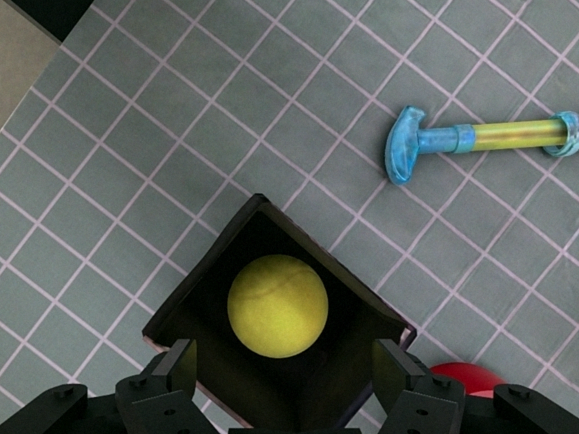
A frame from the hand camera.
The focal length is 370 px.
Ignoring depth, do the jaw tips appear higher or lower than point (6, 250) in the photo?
lower
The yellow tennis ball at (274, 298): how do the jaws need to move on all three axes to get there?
left: 3 millimeters, then up: 12 millimeters, then forward: 65 millimeters
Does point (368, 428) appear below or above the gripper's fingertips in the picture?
below
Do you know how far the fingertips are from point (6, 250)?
250 millimeters
